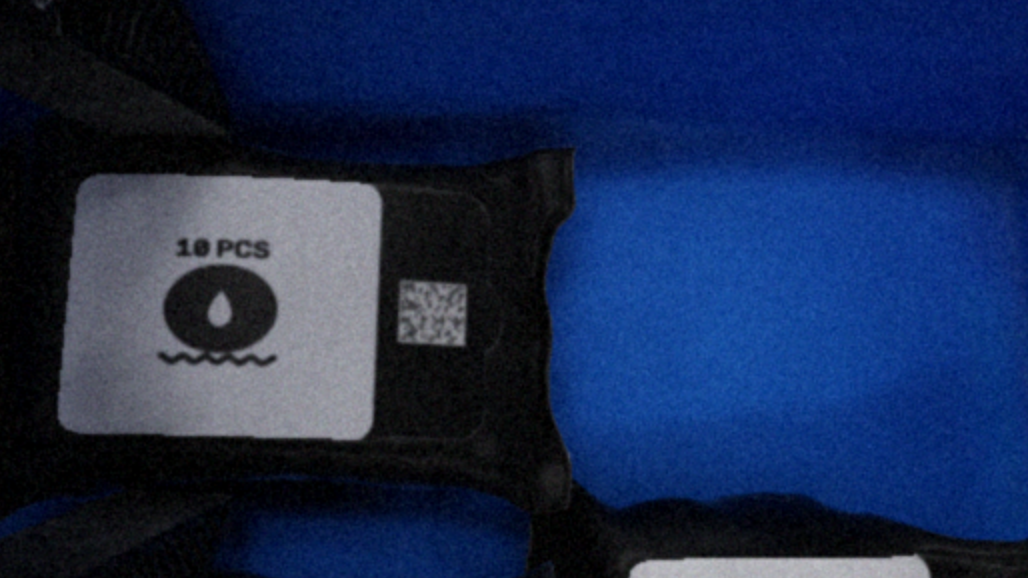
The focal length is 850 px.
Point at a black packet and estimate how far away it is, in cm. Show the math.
Location: (101, 377)
Edges: (257, 479), (262, 146)
Apparent size = sqrt((262 - 257)^2 + (479 - 146)^2) = 333 px
True size: about 7.0 cm
Distance = focal length * true size / apparent size = 850 * 7.0 / 333 = 17.9 cm
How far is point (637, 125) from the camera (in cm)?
22.3
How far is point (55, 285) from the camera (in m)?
0.17
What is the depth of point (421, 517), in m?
0.20
